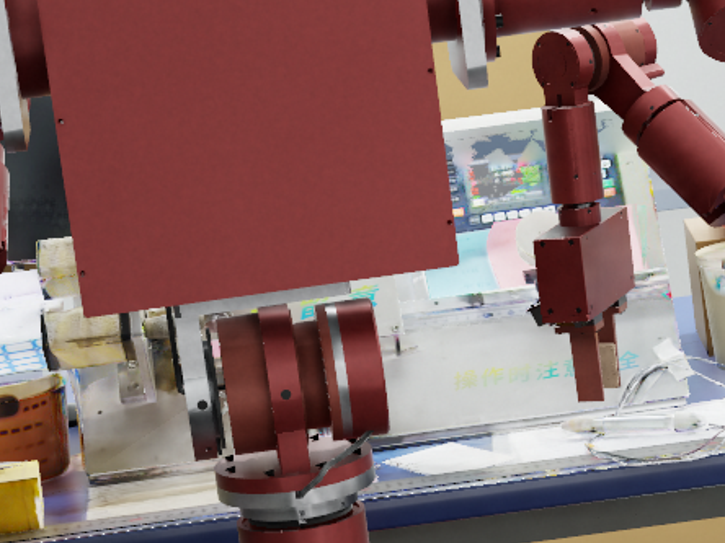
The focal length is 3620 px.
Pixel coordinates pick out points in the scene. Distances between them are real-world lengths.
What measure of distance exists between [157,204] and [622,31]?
59.9 centimetres

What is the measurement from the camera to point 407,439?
129.31 inches

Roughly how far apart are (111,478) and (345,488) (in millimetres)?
550

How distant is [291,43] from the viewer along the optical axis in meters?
2.68

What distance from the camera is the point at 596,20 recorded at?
2760mm

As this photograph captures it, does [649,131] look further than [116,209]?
Yes

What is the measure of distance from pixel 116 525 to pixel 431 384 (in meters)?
0.35

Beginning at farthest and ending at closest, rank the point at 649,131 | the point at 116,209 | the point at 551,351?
the point at 551,351 → the point at 649,131 → the point at 116,209

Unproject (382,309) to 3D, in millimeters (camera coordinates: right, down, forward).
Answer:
(19, 34, 3301)

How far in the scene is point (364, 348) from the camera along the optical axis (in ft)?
9.06

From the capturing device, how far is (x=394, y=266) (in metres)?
2.72

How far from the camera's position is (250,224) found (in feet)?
8.88

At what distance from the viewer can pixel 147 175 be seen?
8.836 feet

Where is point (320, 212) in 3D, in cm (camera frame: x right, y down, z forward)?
(-3.1, -4.4, 270.7)

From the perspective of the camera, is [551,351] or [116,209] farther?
[551,351]

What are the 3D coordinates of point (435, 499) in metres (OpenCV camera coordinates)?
(0.062, 0.196, 3.102)

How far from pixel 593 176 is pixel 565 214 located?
0.135 ft

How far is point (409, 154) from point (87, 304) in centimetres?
26.5

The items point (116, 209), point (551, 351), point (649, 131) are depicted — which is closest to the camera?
point (116, 209)

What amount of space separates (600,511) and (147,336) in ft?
1.43

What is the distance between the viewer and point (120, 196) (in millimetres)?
2694

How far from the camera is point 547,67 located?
3.12 metres
